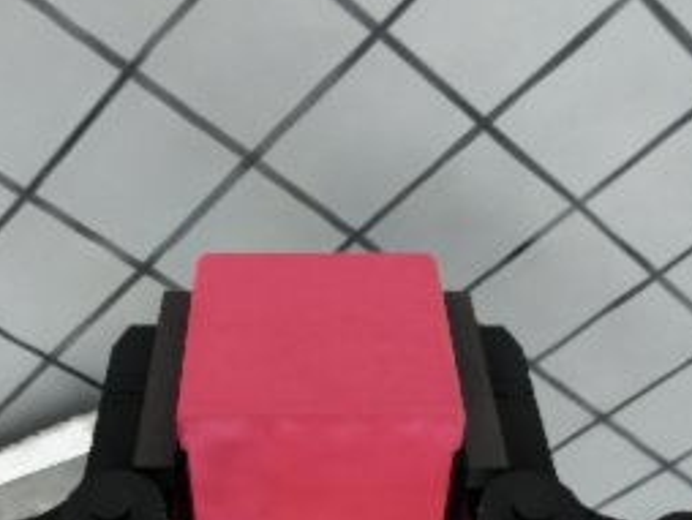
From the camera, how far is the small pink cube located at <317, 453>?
Somewhere near 12.3 cm.
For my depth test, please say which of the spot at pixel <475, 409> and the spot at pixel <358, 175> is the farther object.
My answer is the spot at pixel <358, 175>.
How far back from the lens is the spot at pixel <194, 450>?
Around 12.2 cm.
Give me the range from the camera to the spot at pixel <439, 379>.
It's roughly 12.5 cm from the lens.
